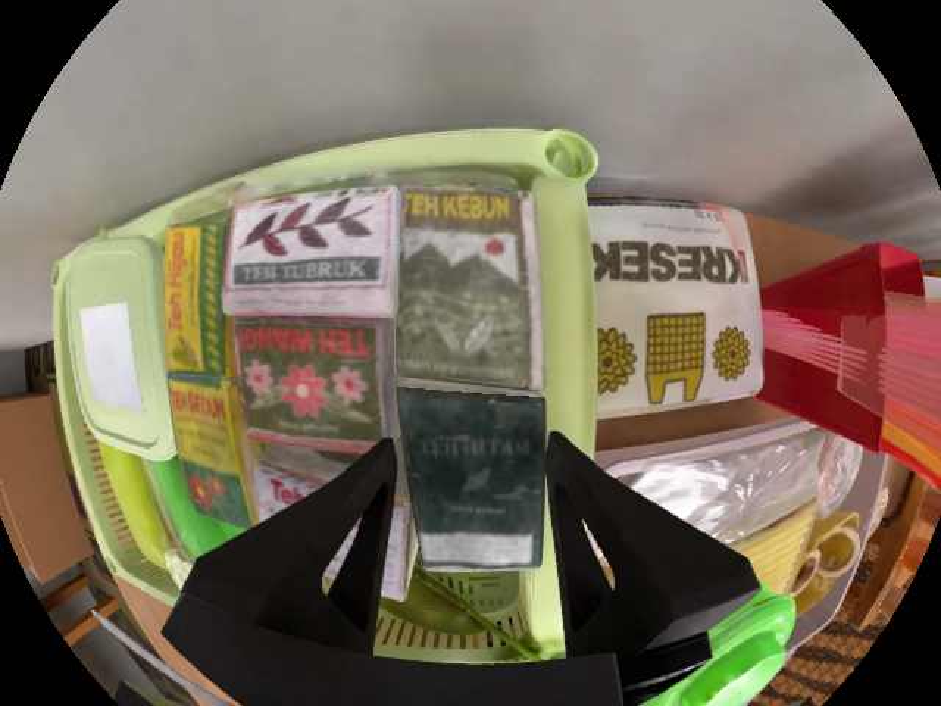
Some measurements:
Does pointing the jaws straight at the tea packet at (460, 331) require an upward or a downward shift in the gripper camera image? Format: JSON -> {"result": "up"}
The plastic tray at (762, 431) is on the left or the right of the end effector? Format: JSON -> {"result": "right"}
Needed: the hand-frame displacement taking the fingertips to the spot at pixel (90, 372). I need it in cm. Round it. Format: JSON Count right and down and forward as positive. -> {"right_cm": -25, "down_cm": -1, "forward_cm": 2}
